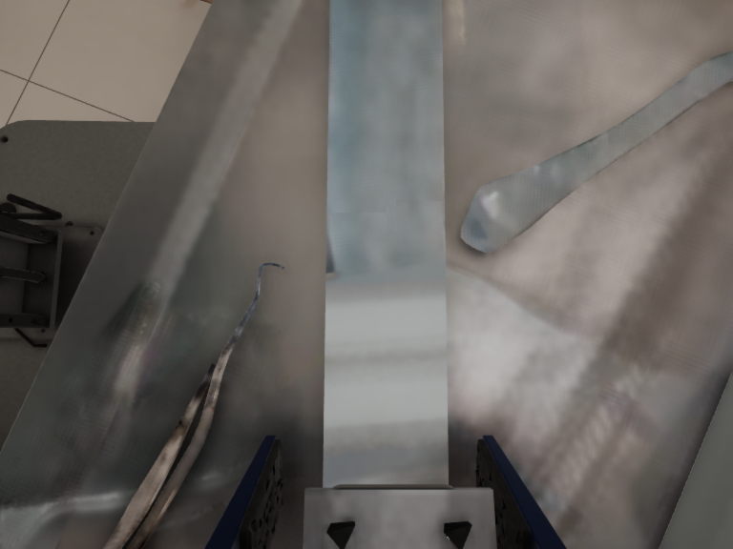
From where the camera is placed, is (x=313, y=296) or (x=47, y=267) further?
(x=47, y=267)

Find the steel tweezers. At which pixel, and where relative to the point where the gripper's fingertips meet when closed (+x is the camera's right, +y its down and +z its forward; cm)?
[136,506], offset (-9.4, 1.8, 1.0)

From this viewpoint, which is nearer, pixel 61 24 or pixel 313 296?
pixel 313 296

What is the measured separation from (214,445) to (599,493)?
154 millimetres

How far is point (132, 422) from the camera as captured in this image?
0.195 metres

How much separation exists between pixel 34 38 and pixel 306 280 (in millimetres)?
1365

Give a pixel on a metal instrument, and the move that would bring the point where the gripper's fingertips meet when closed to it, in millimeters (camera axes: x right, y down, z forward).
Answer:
[199, 438], offset (-70, -7, 14)

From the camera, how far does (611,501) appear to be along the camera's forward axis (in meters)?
0.191

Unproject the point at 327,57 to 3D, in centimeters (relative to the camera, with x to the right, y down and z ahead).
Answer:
(-1.7, -9.5, 21.3)

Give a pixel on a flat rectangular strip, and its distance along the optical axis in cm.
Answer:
(366,165), 20.4 cm

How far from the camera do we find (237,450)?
0.635ft

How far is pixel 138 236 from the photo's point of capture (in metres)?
0.201

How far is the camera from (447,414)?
0.635ft

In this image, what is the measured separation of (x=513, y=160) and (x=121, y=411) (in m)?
0.192

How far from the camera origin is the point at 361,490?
0.069 metres

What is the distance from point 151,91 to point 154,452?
1164mm

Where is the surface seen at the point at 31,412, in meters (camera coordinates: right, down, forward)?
(-0.133, 0.055, 0.193)

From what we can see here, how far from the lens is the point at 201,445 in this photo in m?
0.191

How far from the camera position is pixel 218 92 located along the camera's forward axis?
8.18 inches

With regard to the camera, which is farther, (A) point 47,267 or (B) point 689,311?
(A) point 47,267
